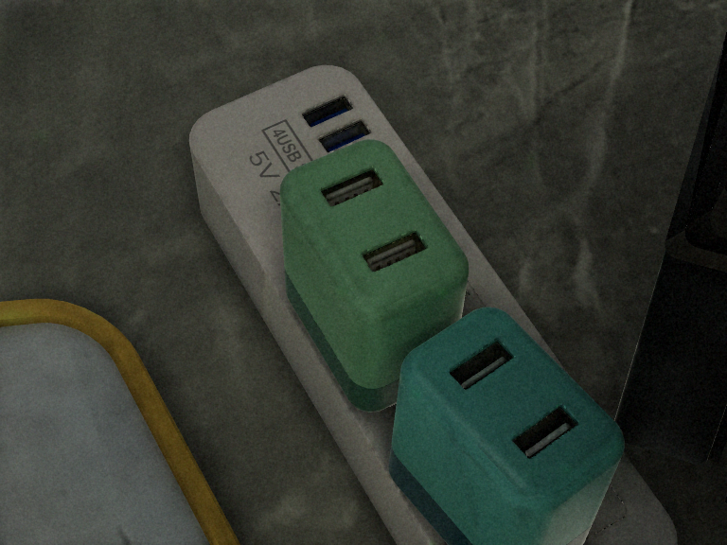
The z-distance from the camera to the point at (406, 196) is 27.0 centimetres.
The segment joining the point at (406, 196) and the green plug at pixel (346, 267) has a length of 2.1 centimetres.
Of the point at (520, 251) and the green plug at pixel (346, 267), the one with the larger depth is the point at (520, 251).
